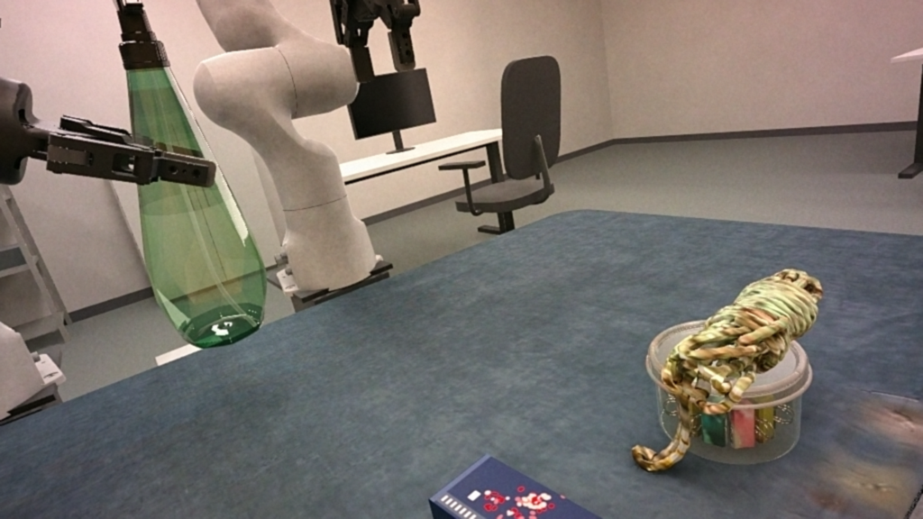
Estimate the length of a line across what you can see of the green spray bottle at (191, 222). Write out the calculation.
True span ≈ 23.5 cm
Endpoints: (144, 68), (229, 344)
Span in the image = sqrt((229 - 144)^2 + (344 - 68)^2) = 289 px
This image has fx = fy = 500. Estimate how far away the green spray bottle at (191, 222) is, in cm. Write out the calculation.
Depth = focal length * true span / span in the image = 500 * 23.5 / 289 = 40.7 cm
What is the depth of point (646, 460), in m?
0.355
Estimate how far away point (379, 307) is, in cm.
72.8
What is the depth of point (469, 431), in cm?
42.3
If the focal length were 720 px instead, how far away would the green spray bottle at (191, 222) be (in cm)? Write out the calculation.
Depth = focal length * true span / span in the image = 720 * 23.5 / 289 = 58.5 cm
